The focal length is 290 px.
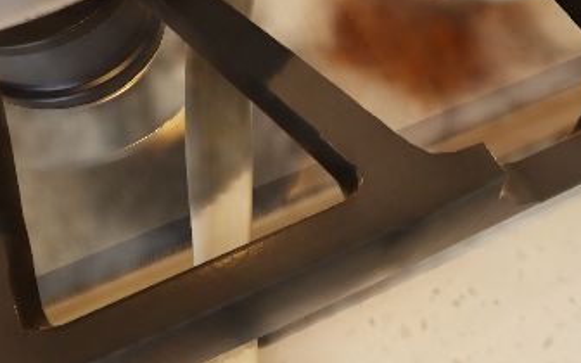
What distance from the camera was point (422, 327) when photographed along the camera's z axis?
0.089 metres

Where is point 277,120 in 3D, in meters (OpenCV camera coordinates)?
(-0.003, -0.011, 0.058)

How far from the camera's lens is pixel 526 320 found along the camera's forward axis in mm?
96

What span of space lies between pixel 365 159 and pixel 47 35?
11.0 centimetres

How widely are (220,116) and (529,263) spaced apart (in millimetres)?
102

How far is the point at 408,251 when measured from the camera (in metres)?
0.056

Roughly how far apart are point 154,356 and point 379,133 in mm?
52

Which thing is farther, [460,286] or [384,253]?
[460,286]

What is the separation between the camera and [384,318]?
8.8cm

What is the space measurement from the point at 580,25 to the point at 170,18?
8.7 cm

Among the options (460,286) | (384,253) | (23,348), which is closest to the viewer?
(23,348)

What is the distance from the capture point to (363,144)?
0.054 meters

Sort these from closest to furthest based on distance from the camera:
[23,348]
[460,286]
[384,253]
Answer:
[23,348], [384,253], [460,286]

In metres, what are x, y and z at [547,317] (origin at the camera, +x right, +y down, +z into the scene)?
(0.072, 0.040, 0.098)

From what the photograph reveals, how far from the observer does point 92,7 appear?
0.097 m

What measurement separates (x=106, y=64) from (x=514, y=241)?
0.157 metres

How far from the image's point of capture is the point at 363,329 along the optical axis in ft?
0.282

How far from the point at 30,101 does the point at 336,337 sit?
0.143 meters

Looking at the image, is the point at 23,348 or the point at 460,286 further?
the point at 460,286

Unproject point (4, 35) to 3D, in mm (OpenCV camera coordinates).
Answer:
(-96, -49, 87)

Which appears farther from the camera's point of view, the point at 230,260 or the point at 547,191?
the point at 547,191

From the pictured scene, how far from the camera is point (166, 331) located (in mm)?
38

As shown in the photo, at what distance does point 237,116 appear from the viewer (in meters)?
0.072
